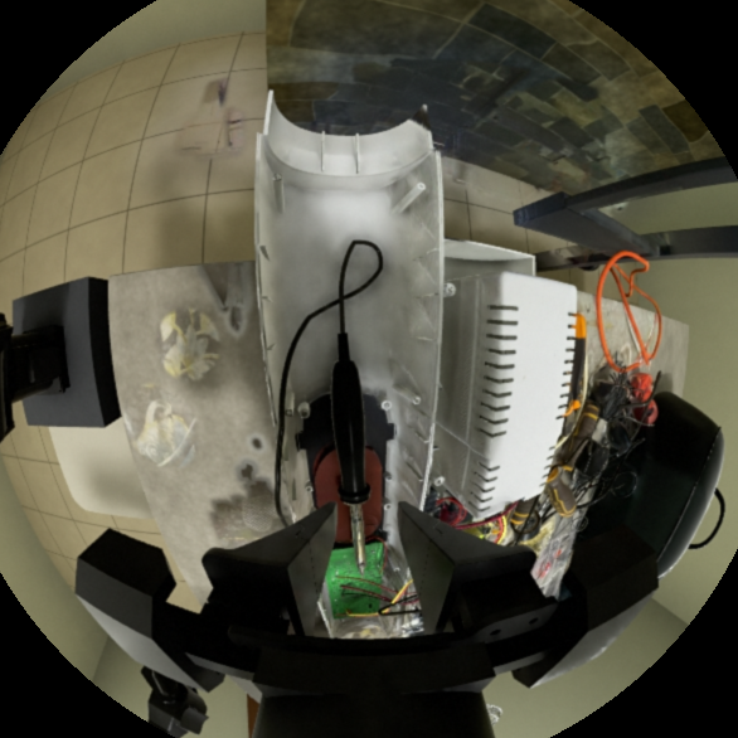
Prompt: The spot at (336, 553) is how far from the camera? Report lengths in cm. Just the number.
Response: 22.9

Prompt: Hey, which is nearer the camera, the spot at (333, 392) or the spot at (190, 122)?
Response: spot at (333, 392)

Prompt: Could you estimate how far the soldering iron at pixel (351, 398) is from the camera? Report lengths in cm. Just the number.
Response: 19.6

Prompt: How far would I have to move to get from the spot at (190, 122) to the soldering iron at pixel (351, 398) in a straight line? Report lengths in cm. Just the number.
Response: 125.7

